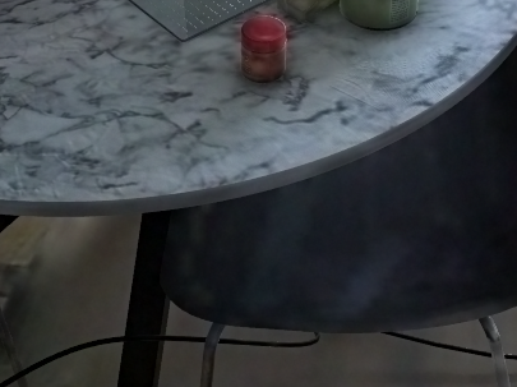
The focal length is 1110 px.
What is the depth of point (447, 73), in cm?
110.8
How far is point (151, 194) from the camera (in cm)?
98.8
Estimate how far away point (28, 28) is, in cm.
117.5
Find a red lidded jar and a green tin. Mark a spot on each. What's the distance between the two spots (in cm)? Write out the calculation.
Red lidded jar: pixel (264, 69), depth ~ 108.6 cm
Green tin: pixel (359, 8), depth ~ 115.2 cm
Offset across the image ~ 11.8 cm
Depth offset = 115.2 - 108.6 = 6.6 cm
Distance = sqrt(offset across the image**2 + depth offset**2) = sqrt(11.8**2 + 6.6**2) = 13.5 cm
